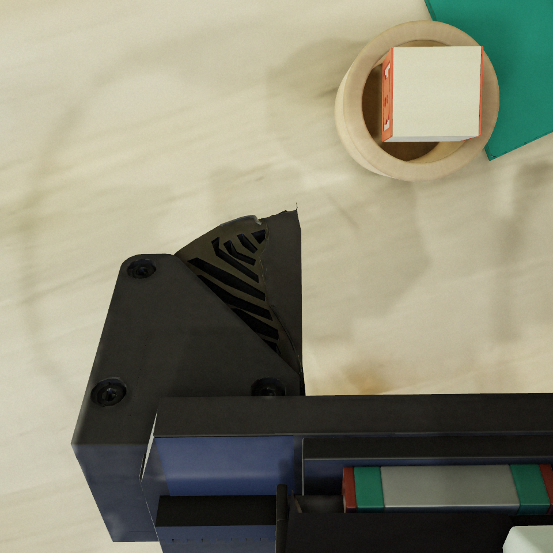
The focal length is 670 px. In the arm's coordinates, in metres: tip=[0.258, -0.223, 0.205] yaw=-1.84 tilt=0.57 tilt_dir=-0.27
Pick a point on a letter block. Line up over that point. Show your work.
Letter block: at (411, 93)
Spot straight below the gripper: (398, 186)
Gap right in the picture ≈ -0.010 m
Gap up in the picture ≈ 0.035 m
Picture right, in the arm's axes = (cos(yaw), sin(yaw)) = (cos(-1.84), sin(-1.84)) = (-0.266, -0.964)
Picture up, in the arm's axes = (-sin(yaw), cos(yaw)) = (0.964, -0.266)
Move = gap right · picture right + gap up · picture up = -0.010 · (-0.266, -0.964) + 0.035 · (0.964, -0.266) = (0.036, 0.000) m
New position = tip + move = (0.258, -0.223) + (0.036, 0.000) = (0.294, -0.223) m
Length of the move = √(0.036² + 0.000²) = 0.036 m
Lined up to begin with (within 0.02 m)? 0.036 ≥ 0.02, so no
